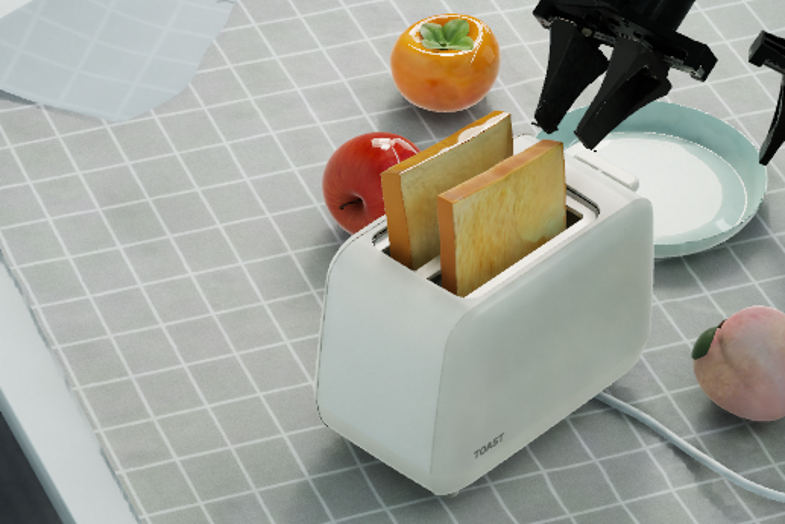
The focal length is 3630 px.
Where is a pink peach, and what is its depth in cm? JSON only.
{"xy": [767, 363], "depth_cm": 250.8}
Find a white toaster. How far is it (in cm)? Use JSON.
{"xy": [383, 325], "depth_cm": 239.6}
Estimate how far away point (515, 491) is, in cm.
248.0
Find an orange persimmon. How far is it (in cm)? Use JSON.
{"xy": [453, 61], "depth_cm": 277.9}
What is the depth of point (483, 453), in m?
2.437
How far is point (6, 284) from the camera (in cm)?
262.9
